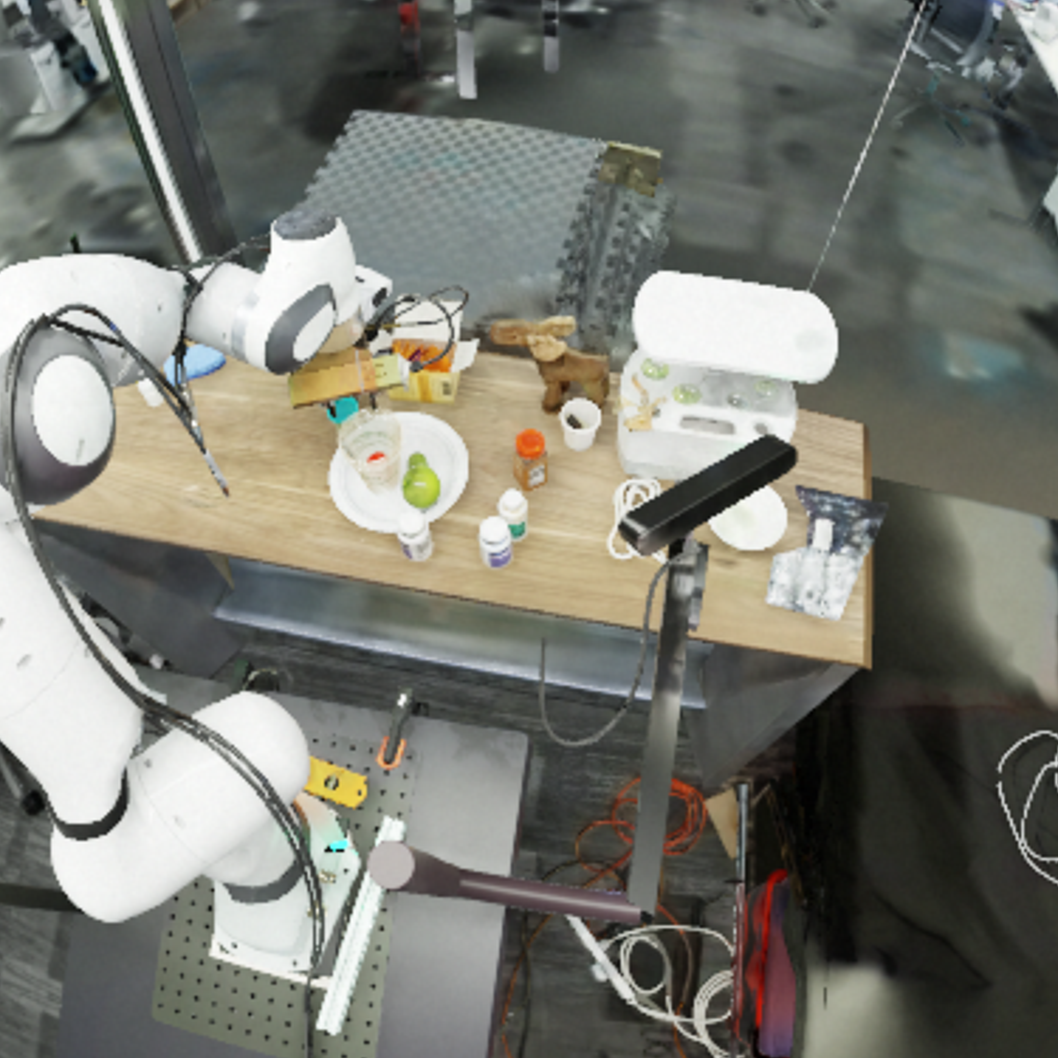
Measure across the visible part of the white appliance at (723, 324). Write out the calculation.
True size ≈ 26.9 cm
Endpoints: (637, 297), (834, 359)
Size in pixels = √((834 − 637)² + (359 − 297)²) = 207 px
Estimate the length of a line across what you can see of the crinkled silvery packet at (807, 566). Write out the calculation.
True size ≈ 12.2 cm
Endpoints: (778, 555), (851, 584)
Size in pixels = √((851 − 778)² + (584 − 555)²) = 79 px
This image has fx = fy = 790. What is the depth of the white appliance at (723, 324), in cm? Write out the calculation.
Depth = focal length × true size / size in pixels = 790 × 26.9 / 207 = 102.7 cm
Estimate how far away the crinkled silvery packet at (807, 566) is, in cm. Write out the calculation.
Depth = focal length × true size / size in pixels = 790 × 12.2 / 79 = 122.0 cm
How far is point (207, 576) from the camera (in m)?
1.79
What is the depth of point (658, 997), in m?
1.87
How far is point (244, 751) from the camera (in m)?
0.55
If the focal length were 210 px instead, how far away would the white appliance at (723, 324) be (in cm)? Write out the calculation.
Depth = focal length × true size / size in pixels = 210 × 26.9 / 207 = 27.3 cm
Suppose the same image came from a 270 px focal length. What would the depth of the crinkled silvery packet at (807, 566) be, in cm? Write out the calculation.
Depth = focal length × true size / size in pixels = 270 × 12.2 / 79 = 41.7 cm
